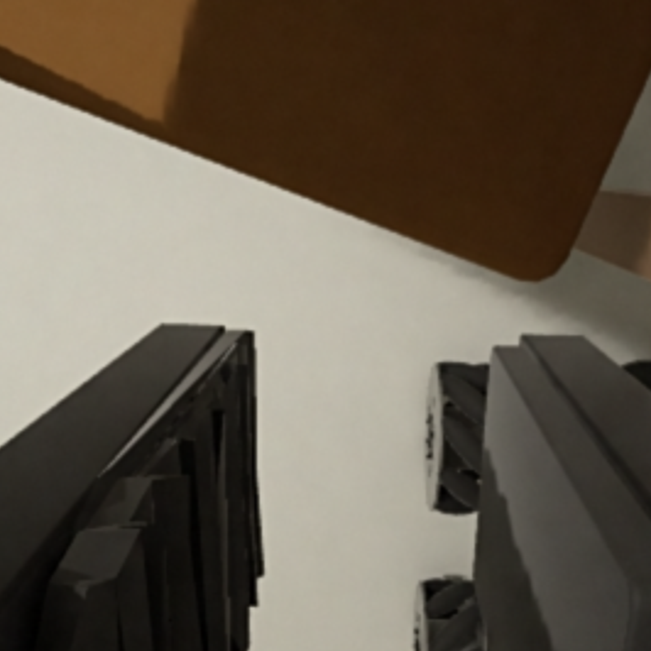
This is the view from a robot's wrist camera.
- What depth does the camera see the point at (30, 451) at?
- 4.6 centimetres
- The point at (600, 383) or the point at (206, 57): which one is nearer the camera?
- The point at (600, 383)
- Determine whether the point at (500, 194) or the point at (368, 331) is closer to the camera.
- The point at (500, 194)
- Looking at this photo, is the point at (258, 111) farther from the camera than the point at (130, 334)? Reply YES or NO.
- NO
